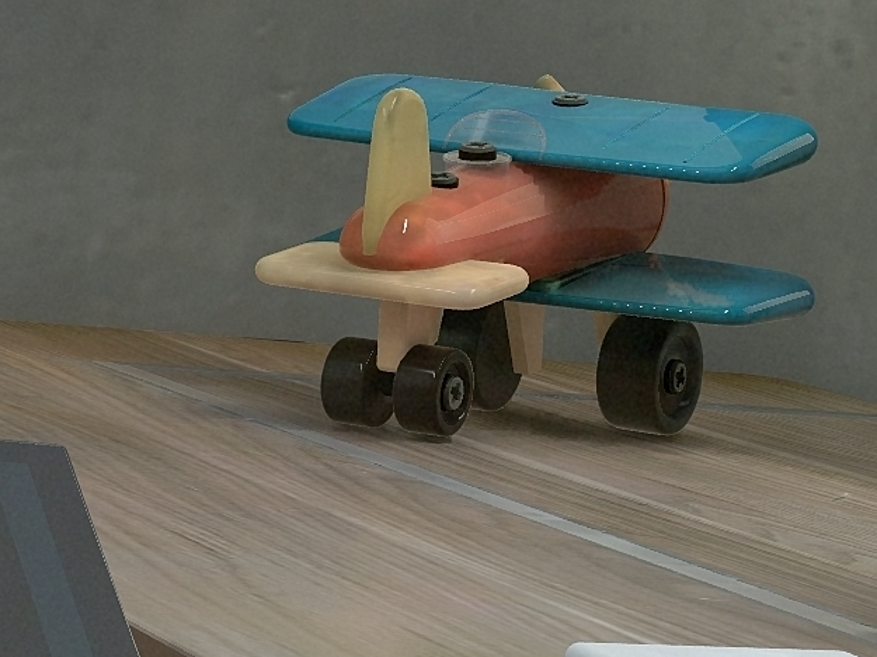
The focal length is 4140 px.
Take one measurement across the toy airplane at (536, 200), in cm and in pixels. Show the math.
Actual span ≈ 14.2 cm
Opposite edges: (536, 81), (536, 372)
Apparent span = 372 - 81 = 291 px
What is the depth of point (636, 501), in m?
1.663
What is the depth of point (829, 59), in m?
2.416
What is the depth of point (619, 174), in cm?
193.3
